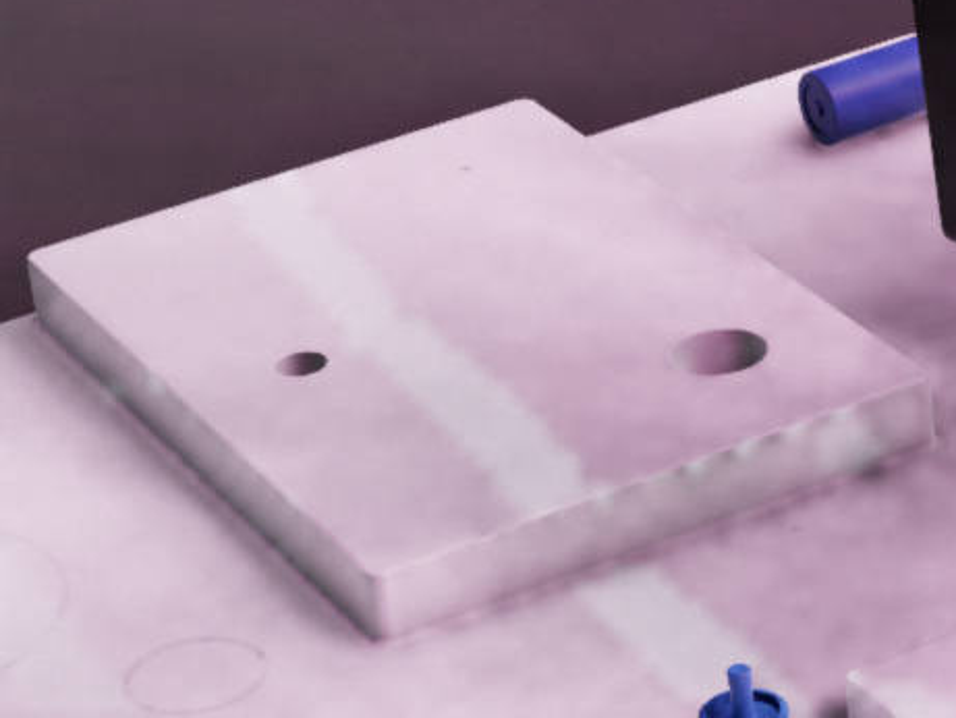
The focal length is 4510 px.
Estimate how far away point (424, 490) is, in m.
0.74
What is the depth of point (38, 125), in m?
0.94
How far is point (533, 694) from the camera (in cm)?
70.4
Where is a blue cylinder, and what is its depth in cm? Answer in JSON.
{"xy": [886, 92], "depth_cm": 87.5}
